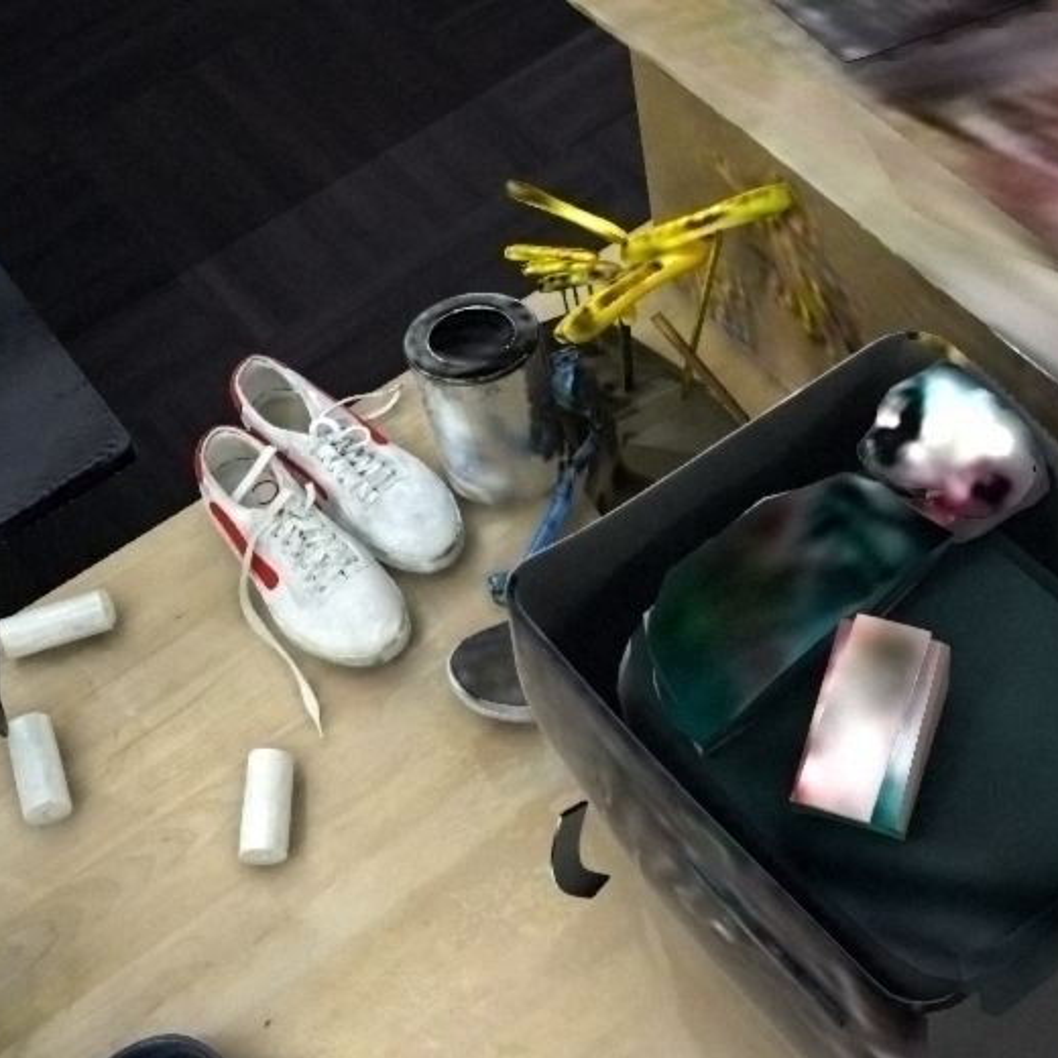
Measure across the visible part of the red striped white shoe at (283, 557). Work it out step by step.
Physical size ≈ 8.0 cm
Opposite edges: (254, 582), (331, 518)
Size in the image = √((331 - 254)² + (582 - 518)²) = 100 px
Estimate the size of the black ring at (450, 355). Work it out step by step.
Physical size ≈ 10.2 cm
Opposite edges: (404, 339), (541, 339)
Size in the image = 541 - 404 = 137 px
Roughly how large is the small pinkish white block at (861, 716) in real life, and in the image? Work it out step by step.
Physical size ≈ 10.5 cm
Opposite edges: (831, 811), (893, 622)
Size in the image = √((893 - 831)² + (811 - 622)²) = 199 px
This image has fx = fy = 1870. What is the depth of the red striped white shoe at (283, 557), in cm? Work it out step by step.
Distance = focal length · physical size / size in the image = 1870 · 8.0 / 100 = 149.6 cm
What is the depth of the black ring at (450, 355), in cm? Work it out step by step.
Distance = focal length · physical size / size in the image = 1870 · 10.2 / 137 = 139.2 cm
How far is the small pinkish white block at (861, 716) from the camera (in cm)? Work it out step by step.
Distance = focal length · physical size / size in the image = 1870 · 10.5 / 199 = 98.7 cm
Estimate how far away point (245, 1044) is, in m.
1.255
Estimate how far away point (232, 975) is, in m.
1.283
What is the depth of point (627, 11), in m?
1.293
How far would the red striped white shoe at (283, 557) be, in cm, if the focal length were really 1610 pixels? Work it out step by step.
Distance = focal length · physical size / size in the image = 1610 · 8.0 / 100 = 128.8 cm
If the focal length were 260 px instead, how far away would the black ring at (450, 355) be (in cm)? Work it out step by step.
Distance = focal length · physical size / size in the image = 260 · 10.2 / 137 = 19.4 cm
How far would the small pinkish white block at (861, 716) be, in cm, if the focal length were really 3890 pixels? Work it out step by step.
Distance = focal length · physical size / size in the image = 3890 · 10.5 / 199 = 205.3 cm
